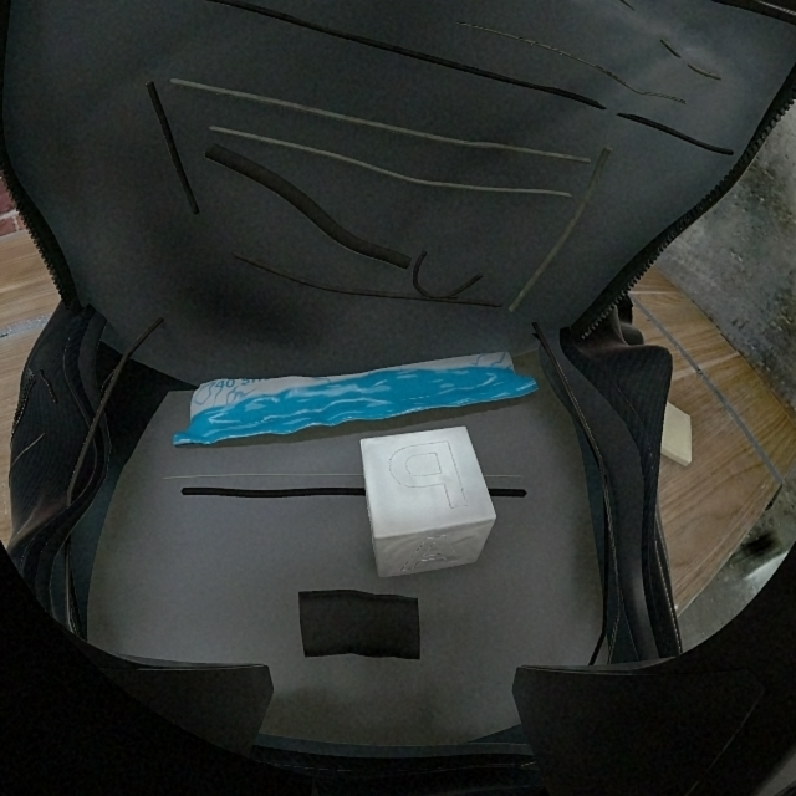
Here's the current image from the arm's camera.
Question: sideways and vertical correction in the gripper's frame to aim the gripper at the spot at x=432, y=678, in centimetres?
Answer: 1.8 centimeters to the right, 5.7 centimeters down.

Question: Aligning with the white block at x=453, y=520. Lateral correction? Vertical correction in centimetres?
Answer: 2.5 centimeters to the right, 2.5 centimeters up.

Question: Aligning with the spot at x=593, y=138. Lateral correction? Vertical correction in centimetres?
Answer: 7.0 centimeters to the right, 17.2 centimeters up.

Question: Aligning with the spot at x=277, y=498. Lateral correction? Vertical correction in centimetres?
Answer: 6.4 centimeters to the left, 1.4 centimeters up.

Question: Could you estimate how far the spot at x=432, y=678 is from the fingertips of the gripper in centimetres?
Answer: About 8.2 centimeters.

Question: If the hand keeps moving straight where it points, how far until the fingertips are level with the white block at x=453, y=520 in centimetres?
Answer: About 6.7 centimeters.

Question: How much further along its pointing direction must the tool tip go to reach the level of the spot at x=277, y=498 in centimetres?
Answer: About 11.5 centimeters.

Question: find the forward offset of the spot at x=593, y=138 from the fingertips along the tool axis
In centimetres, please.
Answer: About 3.5 centimeters.

